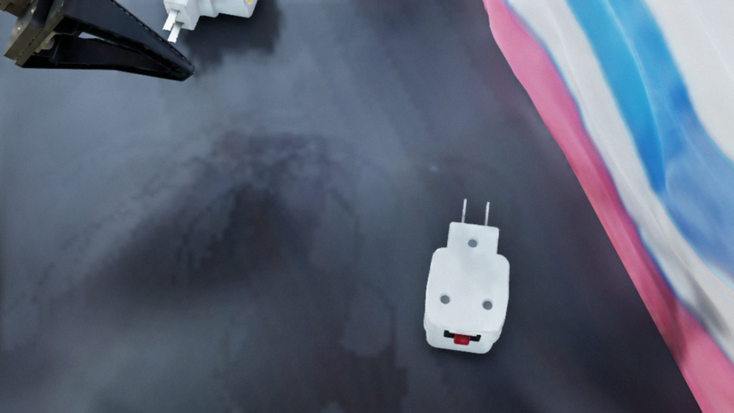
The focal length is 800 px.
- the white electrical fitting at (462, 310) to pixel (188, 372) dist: 161 mm.
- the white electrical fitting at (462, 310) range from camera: 412 mm.
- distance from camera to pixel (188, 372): 453 mm.
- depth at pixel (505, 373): 446 mm.
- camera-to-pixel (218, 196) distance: 499 mm.
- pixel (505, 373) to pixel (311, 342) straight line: 111 mm.
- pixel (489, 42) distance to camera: 541 mm.
